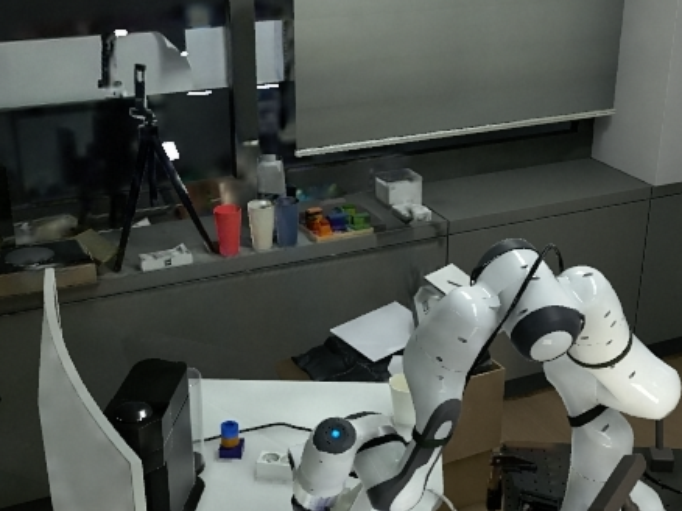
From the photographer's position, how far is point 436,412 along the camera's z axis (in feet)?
5.422

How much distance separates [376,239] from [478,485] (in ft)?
2.891

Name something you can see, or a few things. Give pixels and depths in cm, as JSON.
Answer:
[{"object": "tripod", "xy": [147, 153], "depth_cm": 322.3}]

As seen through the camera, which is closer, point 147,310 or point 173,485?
point 173,485

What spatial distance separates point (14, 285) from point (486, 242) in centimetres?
160.6

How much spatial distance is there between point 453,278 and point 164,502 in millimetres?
1564

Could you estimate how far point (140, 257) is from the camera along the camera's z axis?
3.219m

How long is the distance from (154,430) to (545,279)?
814 millimetres

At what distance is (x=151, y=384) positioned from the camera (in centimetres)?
210.4

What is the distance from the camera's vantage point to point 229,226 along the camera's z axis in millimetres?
3288

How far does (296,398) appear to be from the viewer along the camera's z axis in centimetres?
263.0

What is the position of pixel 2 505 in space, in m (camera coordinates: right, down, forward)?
(-1.049, 0.775, 3.289)

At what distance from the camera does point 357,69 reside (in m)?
3.576

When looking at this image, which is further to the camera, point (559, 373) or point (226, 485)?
point (226, 485)

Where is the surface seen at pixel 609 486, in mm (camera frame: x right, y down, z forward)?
(437, 376, 1684)

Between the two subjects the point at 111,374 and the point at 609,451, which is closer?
the point at 609,451

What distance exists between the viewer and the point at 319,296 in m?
3.506

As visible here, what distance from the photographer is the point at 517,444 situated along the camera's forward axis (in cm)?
235.2
